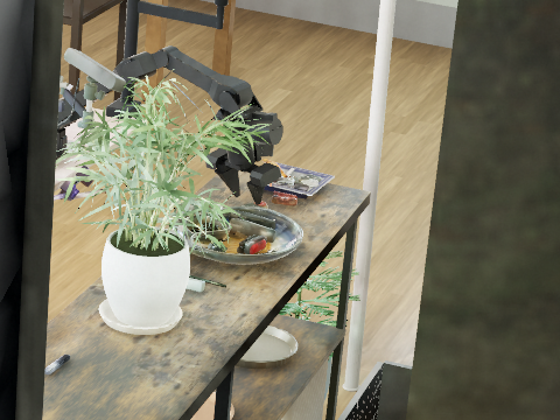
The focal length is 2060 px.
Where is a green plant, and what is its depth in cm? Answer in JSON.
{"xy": [131, 252], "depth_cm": 390.3}
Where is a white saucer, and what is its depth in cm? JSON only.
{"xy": [109, 319], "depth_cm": 395.4}
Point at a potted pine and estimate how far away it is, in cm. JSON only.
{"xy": [326, 275], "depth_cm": 513.3}
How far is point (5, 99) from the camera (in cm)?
261.7
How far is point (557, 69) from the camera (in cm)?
479.7
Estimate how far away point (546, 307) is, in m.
5.004
